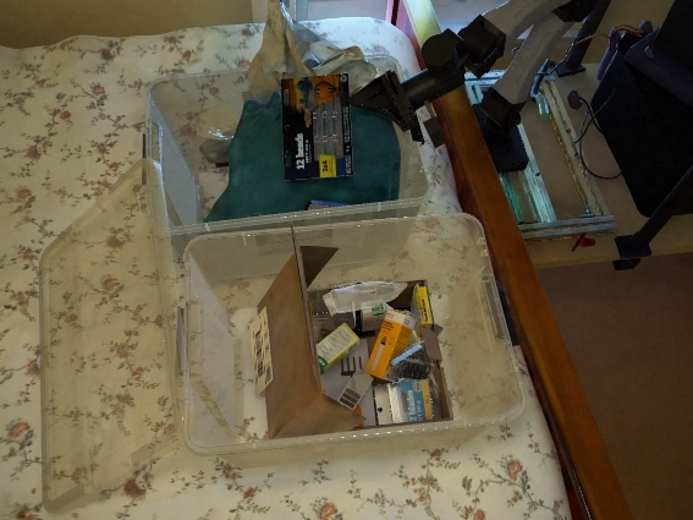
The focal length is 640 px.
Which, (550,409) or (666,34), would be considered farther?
(666,34)

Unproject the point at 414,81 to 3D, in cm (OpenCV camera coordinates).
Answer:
(12.2, -31.8, 113.7)

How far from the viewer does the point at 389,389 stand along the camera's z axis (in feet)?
3.898

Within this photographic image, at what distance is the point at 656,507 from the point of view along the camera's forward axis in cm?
191.4

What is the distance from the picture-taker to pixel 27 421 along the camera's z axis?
121.4 centimetres

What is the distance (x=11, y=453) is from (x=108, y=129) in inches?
30.99

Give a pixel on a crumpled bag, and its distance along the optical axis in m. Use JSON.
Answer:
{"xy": [279, 28], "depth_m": 1.305}

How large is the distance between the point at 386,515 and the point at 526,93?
0.901 meters

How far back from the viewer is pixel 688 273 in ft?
7.645

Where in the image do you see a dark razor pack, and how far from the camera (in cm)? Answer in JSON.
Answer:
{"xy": [314, 124], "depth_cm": 119.4}

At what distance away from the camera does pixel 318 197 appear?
125.8cm

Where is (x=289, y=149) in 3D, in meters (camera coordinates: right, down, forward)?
(-0.107, -0.205, 1.191)

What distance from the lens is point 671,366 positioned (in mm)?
2144

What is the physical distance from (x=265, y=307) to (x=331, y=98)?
418 millimetres

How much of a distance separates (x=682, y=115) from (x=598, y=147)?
22.3 cm

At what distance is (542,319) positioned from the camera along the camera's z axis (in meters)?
1.261

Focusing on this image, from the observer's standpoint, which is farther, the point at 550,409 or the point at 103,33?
the point at 103,33

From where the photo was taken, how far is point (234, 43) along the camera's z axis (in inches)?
67.31

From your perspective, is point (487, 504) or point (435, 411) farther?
point (435, 411)
